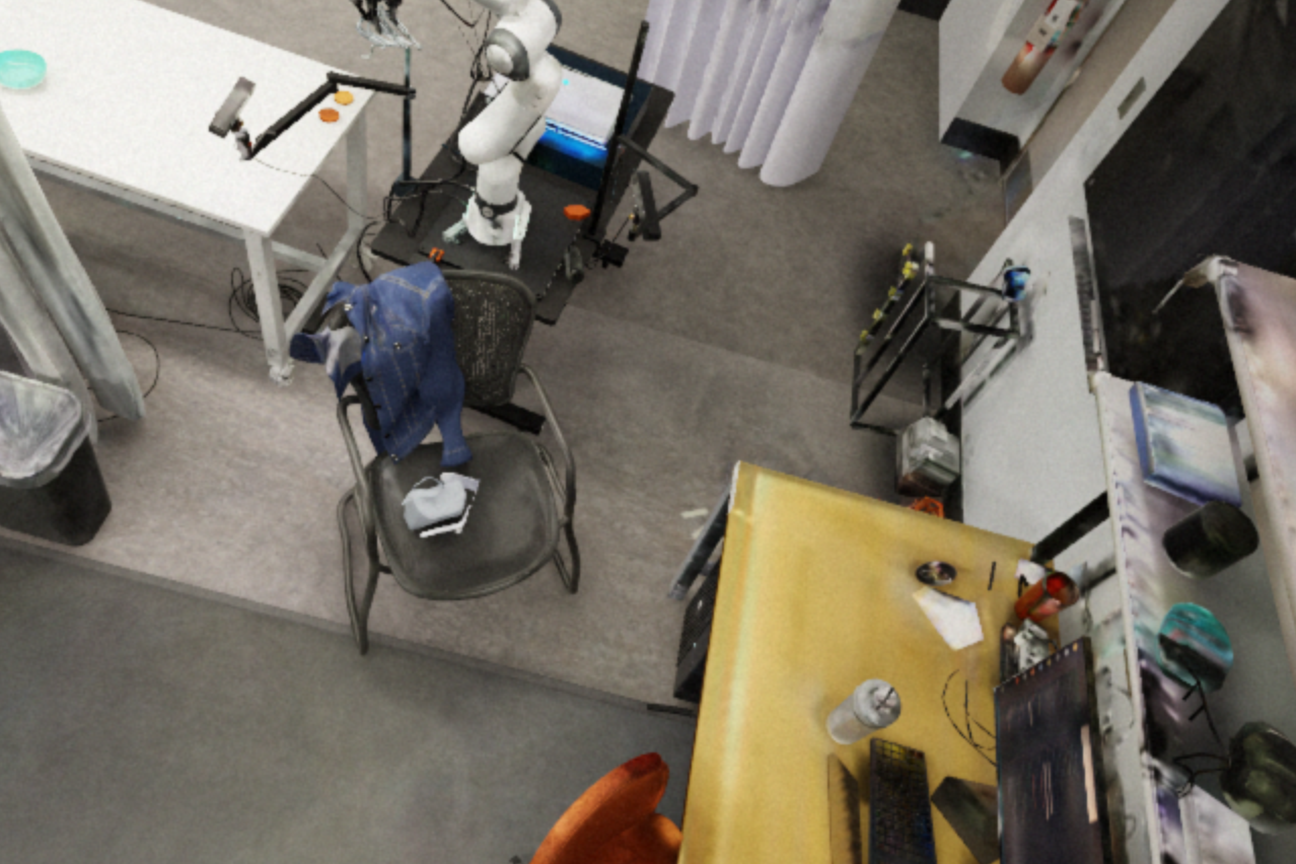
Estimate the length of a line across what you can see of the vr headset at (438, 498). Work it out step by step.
Physical size ≈ 21.2 cm
Opposite edges: (406, 509), (478, 485)
Size in pixels = sqrt((478 - 406)^2 + (509 - 485)^2) = 76 px
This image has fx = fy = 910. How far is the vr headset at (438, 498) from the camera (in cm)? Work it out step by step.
Distance = focal length * physical size / size in pixels = 910 * 21.2 / 76 = 253.8 cm
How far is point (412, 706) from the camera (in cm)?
268.1
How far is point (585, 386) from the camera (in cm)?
341.4
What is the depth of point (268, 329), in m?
2.910
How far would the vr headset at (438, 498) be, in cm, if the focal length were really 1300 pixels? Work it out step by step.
Distance = focal length * physical size / size in pixels = 1300 * 21.2 / 76 = 362.6 cm
